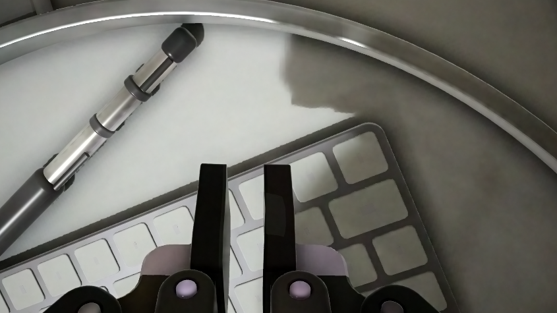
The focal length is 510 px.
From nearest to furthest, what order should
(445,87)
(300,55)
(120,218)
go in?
(445,87)
(300,55)
(120,218)

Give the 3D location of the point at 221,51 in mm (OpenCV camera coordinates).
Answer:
(-22, -41, 197)

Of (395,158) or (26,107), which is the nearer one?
(395,158)

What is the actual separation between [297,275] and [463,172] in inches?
4.03

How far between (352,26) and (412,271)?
0.090 metres

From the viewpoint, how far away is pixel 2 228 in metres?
0.207

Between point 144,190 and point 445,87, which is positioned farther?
point 144,190

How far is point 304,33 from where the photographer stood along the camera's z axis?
179 mm

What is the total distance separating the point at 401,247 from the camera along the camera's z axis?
18.7 centimetres

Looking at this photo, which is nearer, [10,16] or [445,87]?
[445,87]

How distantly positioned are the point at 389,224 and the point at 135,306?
0.106 metres

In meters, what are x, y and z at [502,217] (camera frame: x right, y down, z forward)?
(0.081, 0.022, 0.188)

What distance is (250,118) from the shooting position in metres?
0.198

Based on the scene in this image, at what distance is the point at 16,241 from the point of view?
22.3 cm

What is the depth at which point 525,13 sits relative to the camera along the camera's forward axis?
0.178 metres

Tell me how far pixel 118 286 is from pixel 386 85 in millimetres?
133

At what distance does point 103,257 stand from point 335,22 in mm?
129

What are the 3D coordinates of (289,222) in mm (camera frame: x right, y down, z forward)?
(3, 16, 125)

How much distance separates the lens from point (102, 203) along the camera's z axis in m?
0.214

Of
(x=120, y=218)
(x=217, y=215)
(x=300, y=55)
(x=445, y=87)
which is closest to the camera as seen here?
(x=217, y=215)

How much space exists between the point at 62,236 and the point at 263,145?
0.098m

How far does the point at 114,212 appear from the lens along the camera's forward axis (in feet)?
0.700

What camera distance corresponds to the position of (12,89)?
21.4 centimetres
